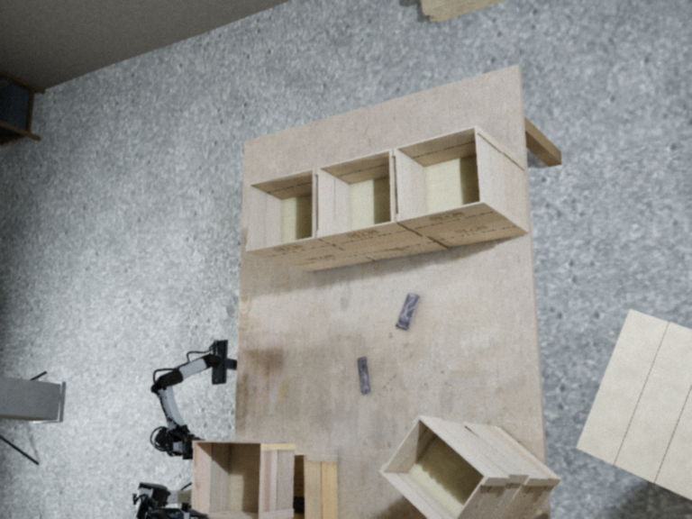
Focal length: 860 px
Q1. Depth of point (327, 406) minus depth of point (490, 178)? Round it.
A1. About 2 ft.

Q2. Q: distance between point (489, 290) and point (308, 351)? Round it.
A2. That's roughly 3 ft.

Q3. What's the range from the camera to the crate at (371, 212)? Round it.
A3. 12 ft.

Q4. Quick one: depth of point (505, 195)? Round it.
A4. 11 ft from the camera.

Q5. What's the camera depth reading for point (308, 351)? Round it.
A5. 13 ft from the camera.

